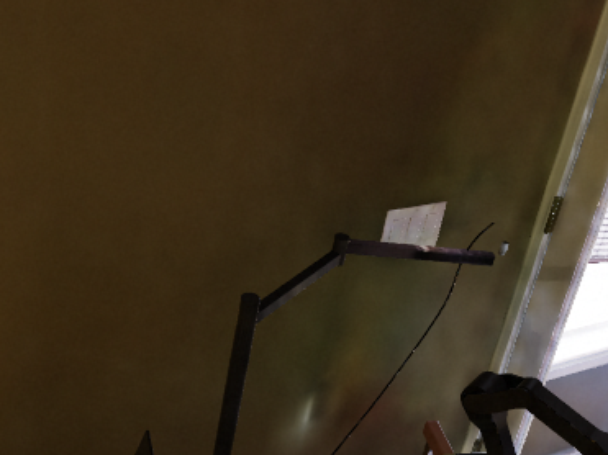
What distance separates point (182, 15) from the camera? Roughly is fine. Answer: The camera is separated from point (182, 15) by 1.8 m.
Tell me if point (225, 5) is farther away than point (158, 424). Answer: no
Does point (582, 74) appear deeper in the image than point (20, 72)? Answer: yes
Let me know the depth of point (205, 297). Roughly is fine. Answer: Point (205, 297) appears at a camera distance of 2.1 m.
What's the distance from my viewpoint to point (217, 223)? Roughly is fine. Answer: The range from the camera to point (217, 223) is 2.0 m.
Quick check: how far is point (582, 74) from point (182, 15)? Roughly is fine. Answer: The real-world distance between point (582, 74) and point (182, 15) is approximately 1.0 m.
